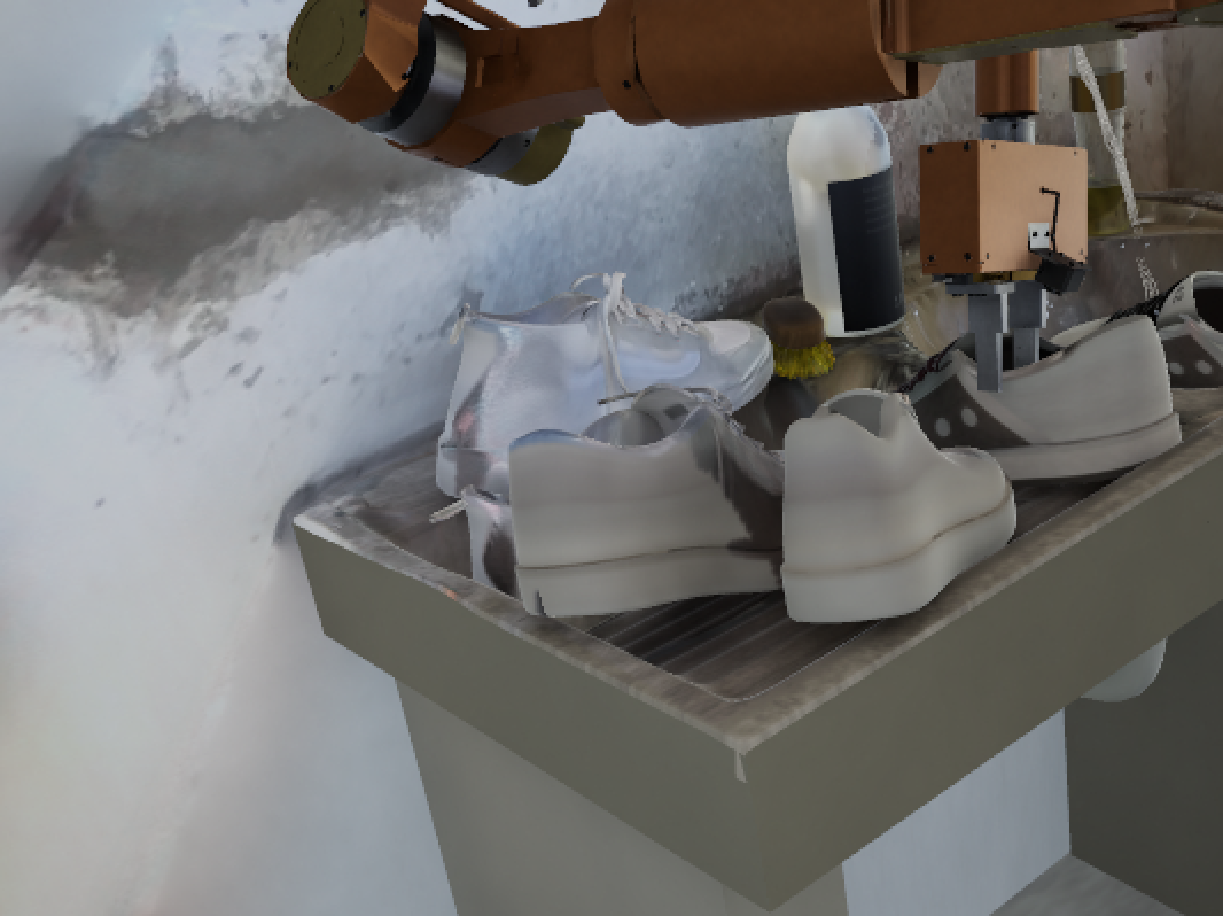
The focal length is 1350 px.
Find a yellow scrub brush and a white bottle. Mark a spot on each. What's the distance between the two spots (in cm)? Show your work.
Yellow scrub brush: at (801, 329), depth ~ 115.7 cm
White bottle: at (827, 200), depth ~ 119.4 cm
Difference across the image ~ 12.0 cm
Depth difference = 119.4 - 115.7 = 3.7 cm
Straight-line distance = sqrt(difference across the image**2 + depth difference**2) = sqrt(12.0**2 + 3.7**2) = 12.6 cm
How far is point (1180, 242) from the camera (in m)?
1.398
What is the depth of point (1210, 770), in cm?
159.8
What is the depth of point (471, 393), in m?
0.994
